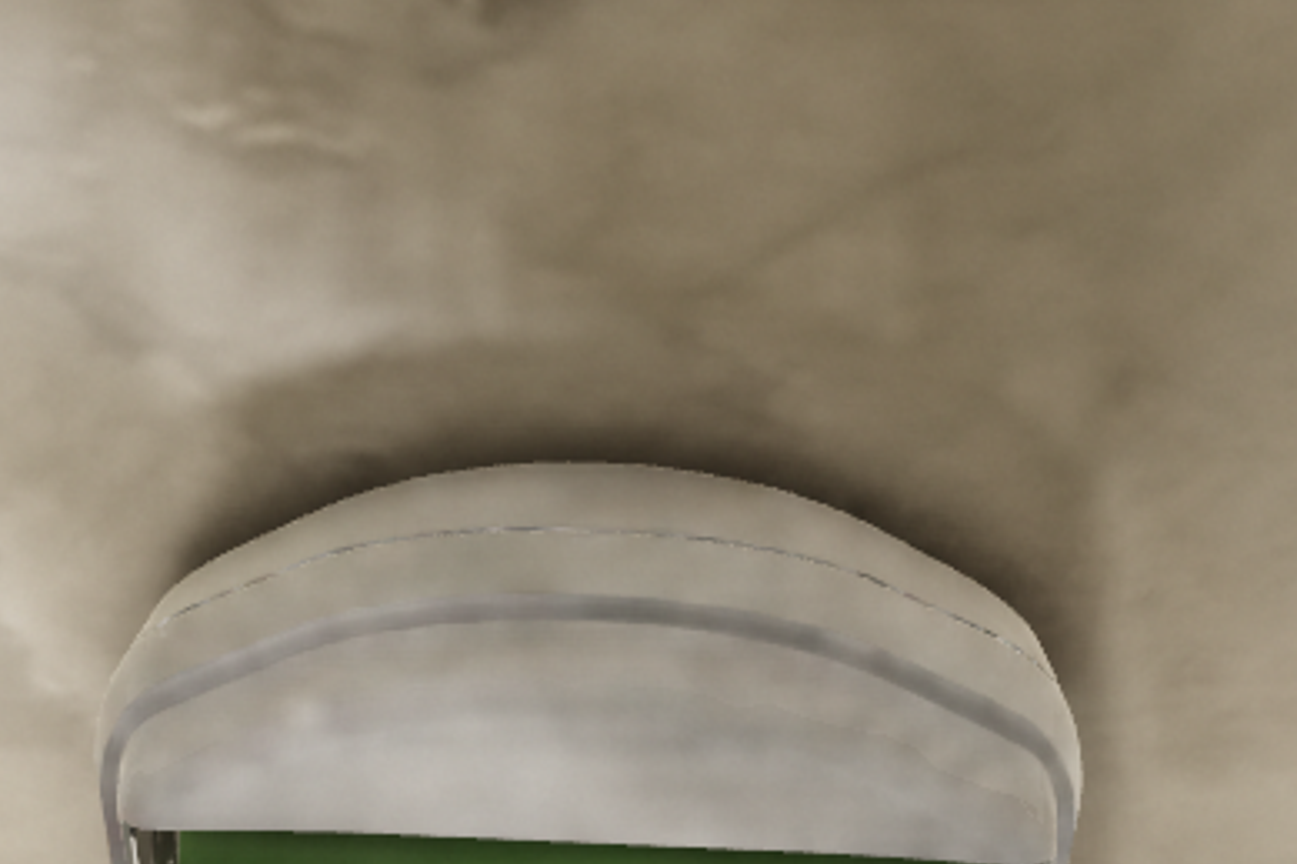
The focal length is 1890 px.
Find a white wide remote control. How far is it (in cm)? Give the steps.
Location: (651, 688)
Opposite edges: (96, 737), (1076, 737)
Size in pixels = 1076 - 96 = 980 px
True size ≈ 5.0 cm
Depth = focal length * true size / size in pixels = 1890 * 5.0 / 980 = 9.6 cm
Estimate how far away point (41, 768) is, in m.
0.118
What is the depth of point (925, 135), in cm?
9.5
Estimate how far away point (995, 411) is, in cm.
10.3
